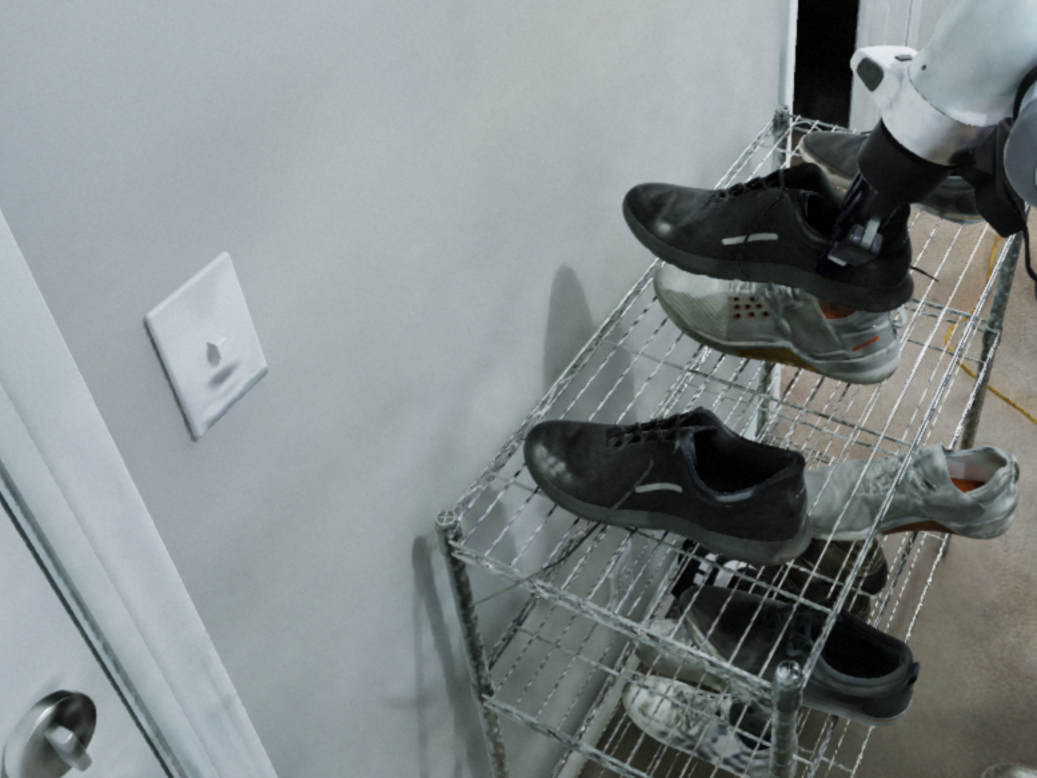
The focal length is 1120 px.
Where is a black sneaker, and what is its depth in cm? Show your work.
Location: (714, 485)
Endpoints: (528, 432), (807, 507)
Size in pixels = √((807 − 528)² + (507 − 432)²) = 289 px
True size ≈ 30.0 cm
Distance from the camera = focal length × true size / size in pixels = 1120 × 30.0 / 289 = 116.3 cm
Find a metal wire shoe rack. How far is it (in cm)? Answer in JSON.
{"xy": [481, 682], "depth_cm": 131.3}
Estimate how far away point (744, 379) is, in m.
2.196
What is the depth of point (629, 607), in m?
1.897
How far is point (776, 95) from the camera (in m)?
1.921
